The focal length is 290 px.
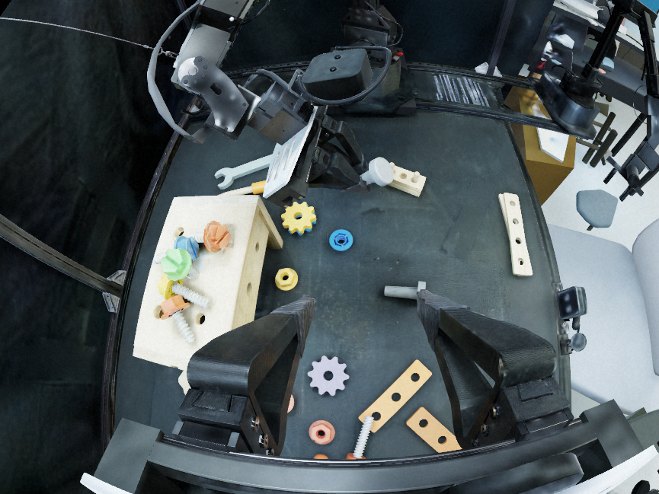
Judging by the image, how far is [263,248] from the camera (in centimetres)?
37.0

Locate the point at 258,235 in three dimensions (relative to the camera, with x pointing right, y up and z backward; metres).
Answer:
(-0.087, 0.014, -0.352)

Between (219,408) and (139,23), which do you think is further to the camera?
(139,23)

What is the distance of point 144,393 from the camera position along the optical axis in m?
0.362

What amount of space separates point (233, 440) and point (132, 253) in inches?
20.31

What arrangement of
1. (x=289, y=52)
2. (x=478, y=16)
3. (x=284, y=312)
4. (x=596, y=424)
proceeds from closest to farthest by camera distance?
(x=596, y=424), (x=284, y=312), (x=478, y=16), (x=289, y=52)

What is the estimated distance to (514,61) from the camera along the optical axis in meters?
0.567

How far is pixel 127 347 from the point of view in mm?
395

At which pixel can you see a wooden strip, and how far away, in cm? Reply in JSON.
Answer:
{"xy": [514, 231], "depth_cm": 40.4}

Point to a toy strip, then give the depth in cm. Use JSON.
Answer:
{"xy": [400, 384], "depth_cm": 33.8}

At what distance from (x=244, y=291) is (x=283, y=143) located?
6.41 inches

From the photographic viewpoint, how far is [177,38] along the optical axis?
51.0cm

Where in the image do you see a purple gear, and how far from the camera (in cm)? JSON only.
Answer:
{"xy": [338, 380], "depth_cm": 34.5}

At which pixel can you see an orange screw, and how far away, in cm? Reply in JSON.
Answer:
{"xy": [219, 239], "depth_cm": 29.0}

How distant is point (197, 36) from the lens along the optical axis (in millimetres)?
188

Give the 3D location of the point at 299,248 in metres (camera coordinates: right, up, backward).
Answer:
(-0.046, -0.002, -0.439)

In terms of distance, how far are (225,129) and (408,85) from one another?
46.3cm

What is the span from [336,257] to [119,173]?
0.423 meters

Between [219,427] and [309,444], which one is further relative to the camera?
[309,444]

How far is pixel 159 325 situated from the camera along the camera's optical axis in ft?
0.905

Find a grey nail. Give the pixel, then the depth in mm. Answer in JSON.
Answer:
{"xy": [381, 167], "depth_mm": 311}

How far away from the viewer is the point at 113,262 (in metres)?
0.426
